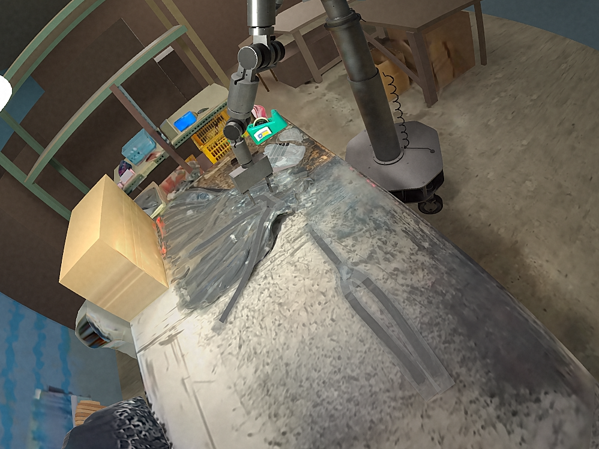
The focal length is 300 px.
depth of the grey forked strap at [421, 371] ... 0.658 m
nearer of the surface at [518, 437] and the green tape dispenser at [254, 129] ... the surface at [518, 437]
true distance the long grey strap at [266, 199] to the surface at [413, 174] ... 0.835 m
